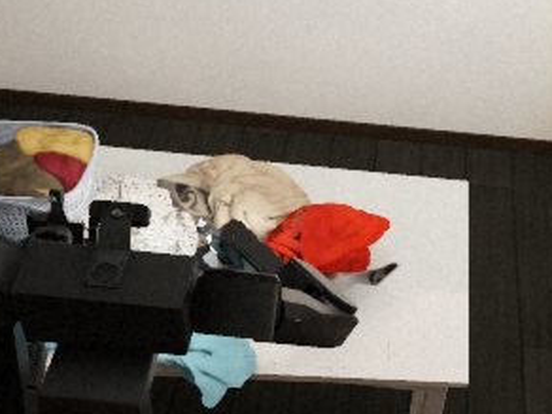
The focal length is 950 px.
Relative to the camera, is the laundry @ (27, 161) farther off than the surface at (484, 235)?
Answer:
no
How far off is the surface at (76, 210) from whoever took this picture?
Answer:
2.27 m
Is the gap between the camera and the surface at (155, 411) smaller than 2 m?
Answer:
no
